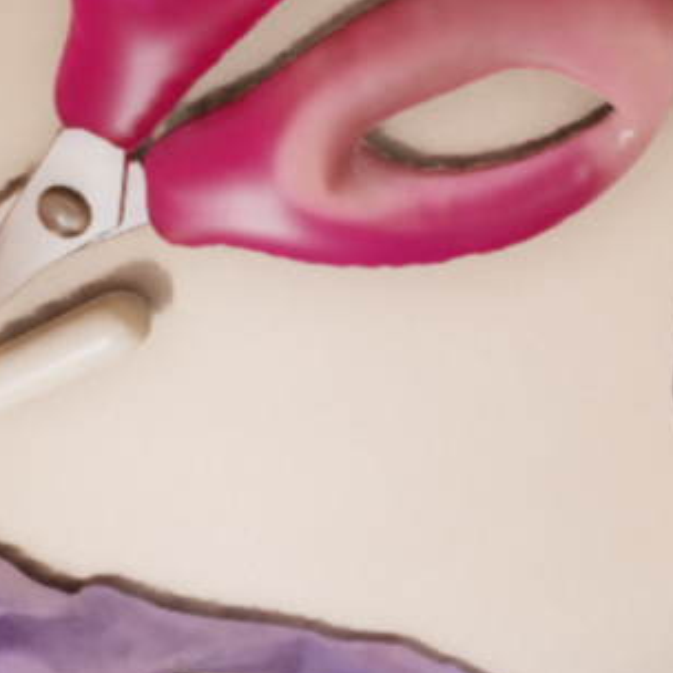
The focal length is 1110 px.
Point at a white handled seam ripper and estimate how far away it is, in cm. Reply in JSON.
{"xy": [47, 366], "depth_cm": 19.1}
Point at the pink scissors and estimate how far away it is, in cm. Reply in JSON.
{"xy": [638, 27], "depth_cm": 13.5}
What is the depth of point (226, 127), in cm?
15.8
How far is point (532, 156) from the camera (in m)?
0.153
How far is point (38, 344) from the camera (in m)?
0.191
